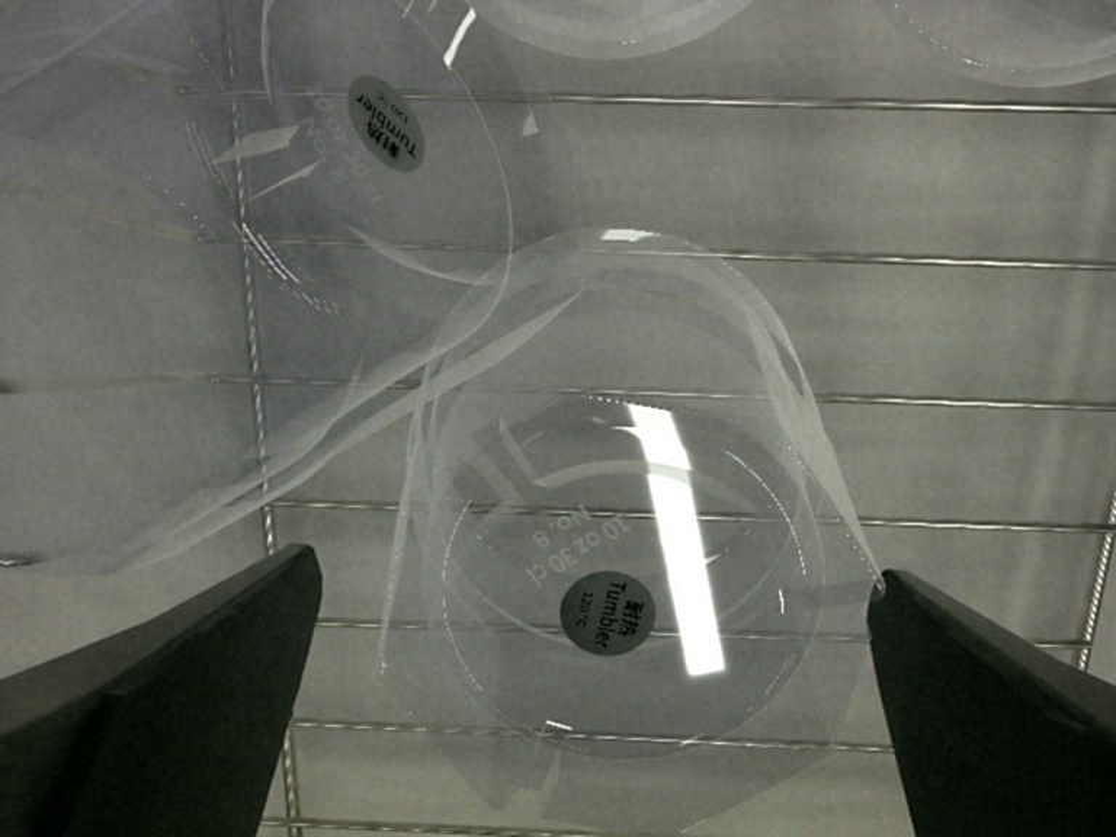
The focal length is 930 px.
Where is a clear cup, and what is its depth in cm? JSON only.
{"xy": [577, 618], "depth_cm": 12.5}
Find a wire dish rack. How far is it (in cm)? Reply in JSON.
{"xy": [656, 99], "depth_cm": 18.3}
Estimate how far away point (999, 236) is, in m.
0.215
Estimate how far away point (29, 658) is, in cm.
26.5
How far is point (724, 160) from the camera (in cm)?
21.3
